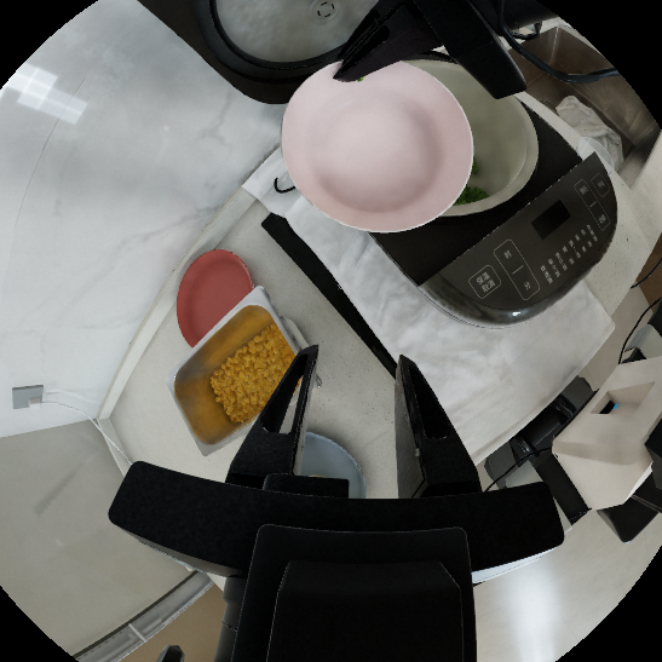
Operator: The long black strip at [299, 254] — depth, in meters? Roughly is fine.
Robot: ~0.44 m
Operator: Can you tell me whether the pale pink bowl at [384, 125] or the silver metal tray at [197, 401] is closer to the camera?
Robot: The pale pink bowl
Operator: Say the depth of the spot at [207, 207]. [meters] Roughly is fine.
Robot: ~0.43 m
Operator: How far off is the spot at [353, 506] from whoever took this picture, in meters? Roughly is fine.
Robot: ~0.05 m
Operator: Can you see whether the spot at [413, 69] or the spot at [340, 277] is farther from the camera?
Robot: The spot at [340, 277]
